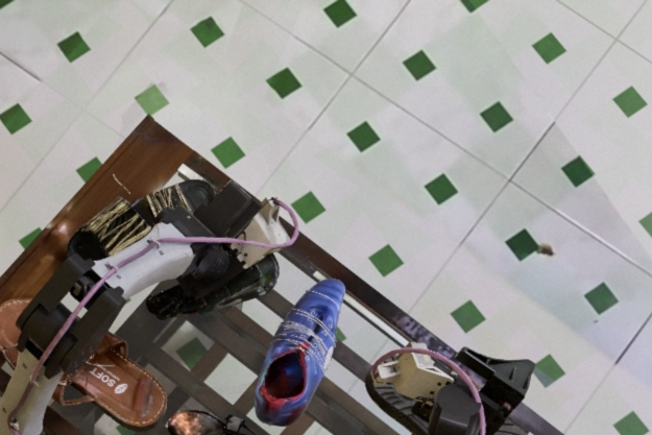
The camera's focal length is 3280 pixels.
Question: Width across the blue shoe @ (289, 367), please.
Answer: Approximately 0.08 m

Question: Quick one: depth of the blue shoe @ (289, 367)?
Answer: Approximately 4.50 m

